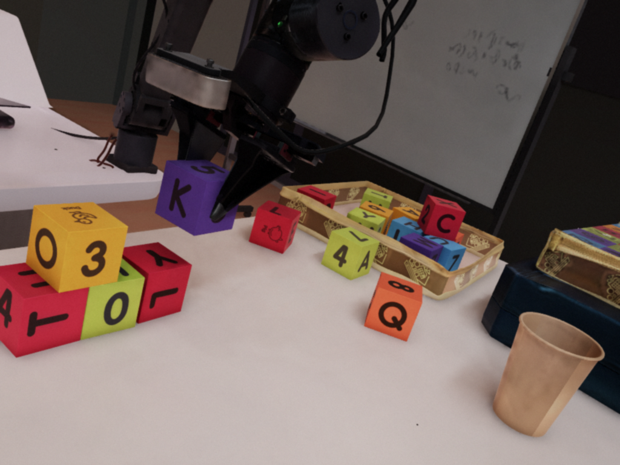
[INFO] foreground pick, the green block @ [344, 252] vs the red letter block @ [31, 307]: red letter block
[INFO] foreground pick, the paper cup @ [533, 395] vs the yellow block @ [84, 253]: yellow block
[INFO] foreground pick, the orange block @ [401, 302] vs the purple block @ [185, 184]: purple block
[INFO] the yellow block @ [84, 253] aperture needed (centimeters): 7.0
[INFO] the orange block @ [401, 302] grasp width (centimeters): 5.4
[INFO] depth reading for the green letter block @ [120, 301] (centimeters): 45.6
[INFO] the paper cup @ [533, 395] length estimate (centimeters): 11.3
